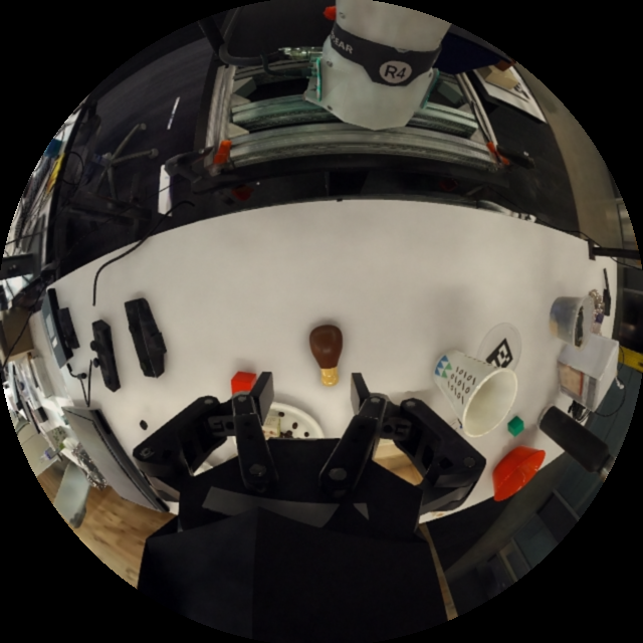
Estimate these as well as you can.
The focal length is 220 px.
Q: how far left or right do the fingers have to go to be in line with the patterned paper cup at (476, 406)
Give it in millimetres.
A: 222 mm to the right.
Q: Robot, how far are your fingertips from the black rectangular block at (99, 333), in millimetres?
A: 417 mm.
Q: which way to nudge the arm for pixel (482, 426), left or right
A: Right.
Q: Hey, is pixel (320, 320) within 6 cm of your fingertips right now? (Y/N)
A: N.
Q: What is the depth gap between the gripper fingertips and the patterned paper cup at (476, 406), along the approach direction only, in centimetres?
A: 6.7 cm.
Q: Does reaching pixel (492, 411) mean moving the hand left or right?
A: Right.
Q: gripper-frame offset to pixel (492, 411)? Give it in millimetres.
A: 231 mm to the right; 83 mm down; 41 mm forward.
